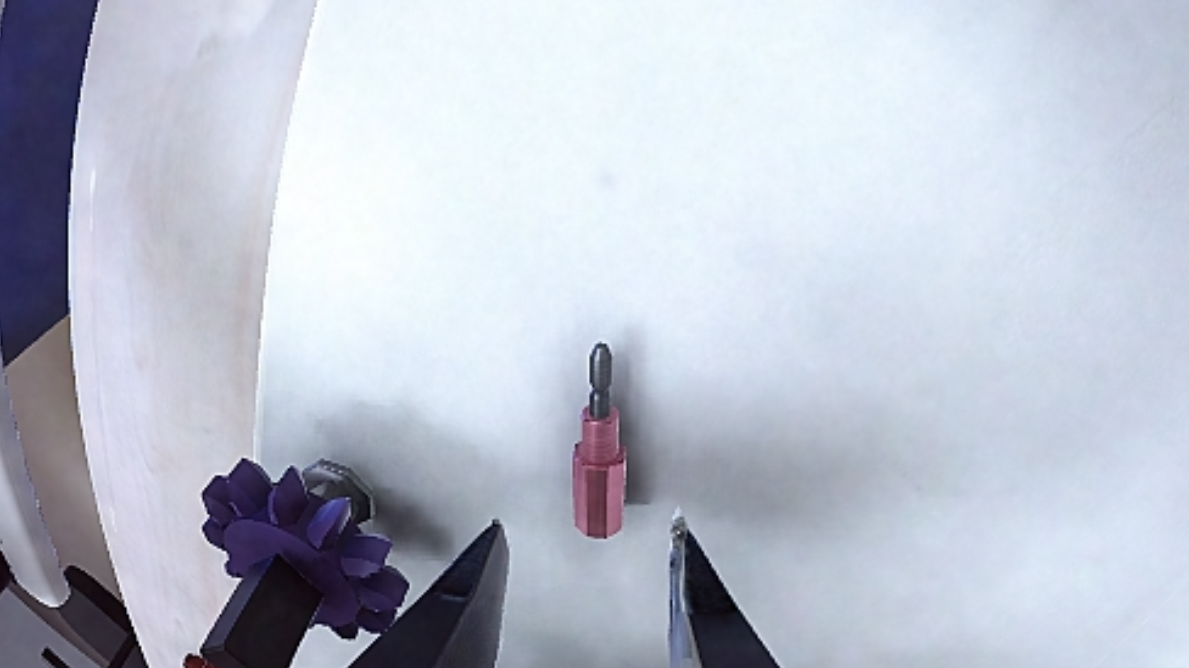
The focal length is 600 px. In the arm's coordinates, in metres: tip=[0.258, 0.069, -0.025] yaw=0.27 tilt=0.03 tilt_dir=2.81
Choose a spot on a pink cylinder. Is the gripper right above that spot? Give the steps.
Pink cylinder: at (600, 479)
Where the gripper would land: (593, 503)
Error right in the picture: about 0.002 m
Error up in the picture: about 0.007 m
Picture right, in the arm's axes = (cos(yaw), sin(yaw)) = (cos(0.27), sin(0.27)) = (0.964, 0.267)
Picture up, in the arm's axes = (-sin(yaw), cos(yaw)) = (-0.267, 0.964)
Move = error right * picture right + error up * picture up = 0.002 * (0.964, 0.267) + 0.007 * (-0.267, 0.964) = (0.000, 0.007) m
Target = tip + move = (0.258, 0.069) + (0.000, 0.007) = (0.258, 0.076) m
Length of the move = sqrt(0.000^2 + 0.007^2) = 0.007 m
Lined up (within 0.02 m)? 0.007 < 0.02, so yes
